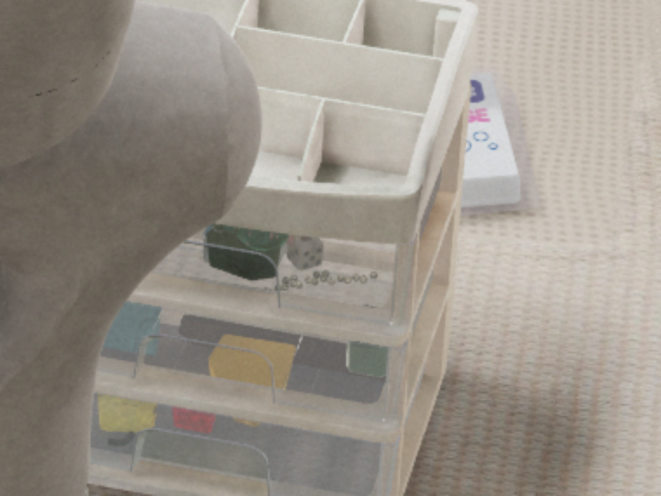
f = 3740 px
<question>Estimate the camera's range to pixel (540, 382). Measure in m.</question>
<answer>2.1</answer>
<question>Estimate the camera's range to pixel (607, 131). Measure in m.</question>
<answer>2.3</answer>
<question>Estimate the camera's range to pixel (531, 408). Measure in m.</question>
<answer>2.1</answer>
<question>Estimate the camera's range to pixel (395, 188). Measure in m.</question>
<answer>1.9</answer>
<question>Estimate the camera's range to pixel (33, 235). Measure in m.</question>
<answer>1.6</answer>
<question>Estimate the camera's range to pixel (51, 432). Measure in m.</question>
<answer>1.7</answer>
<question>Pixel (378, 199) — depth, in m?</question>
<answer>1.9</answer>
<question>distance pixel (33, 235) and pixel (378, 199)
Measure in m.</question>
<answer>0.3</answer>
